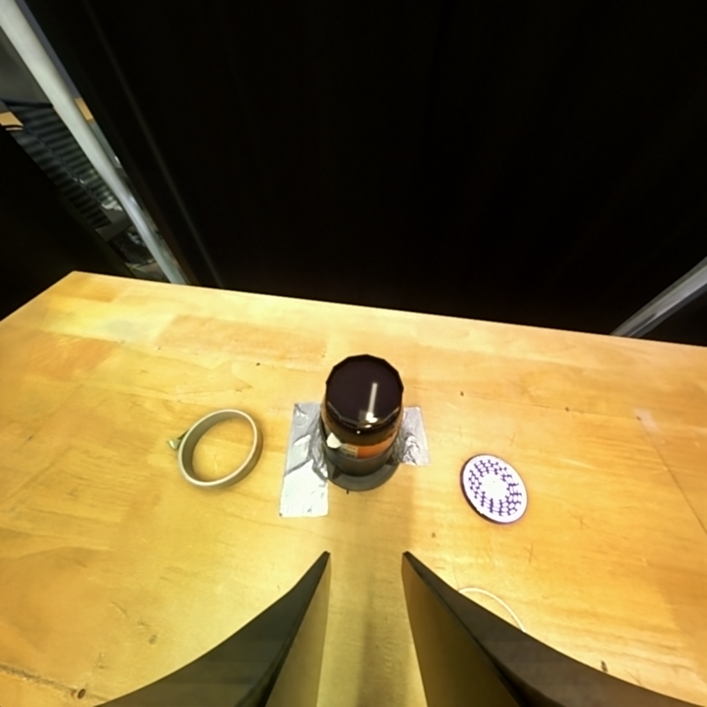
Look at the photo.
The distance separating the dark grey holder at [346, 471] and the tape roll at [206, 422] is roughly 17.6 centimetres.
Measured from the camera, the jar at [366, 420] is 17.1 centimetres away.
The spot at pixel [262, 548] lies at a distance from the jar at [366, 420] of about 17.9 centimetres.
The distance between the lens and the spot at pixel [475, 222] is 54.5 centimetres.
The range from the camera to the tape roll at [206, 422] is 29.2 centimetres.
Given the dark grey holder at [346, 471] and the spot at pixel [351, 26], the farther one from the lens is the spot at pixel [351, 26].
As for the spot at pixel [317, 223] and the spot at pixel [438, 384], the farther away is the spot at pixel [317, 223].
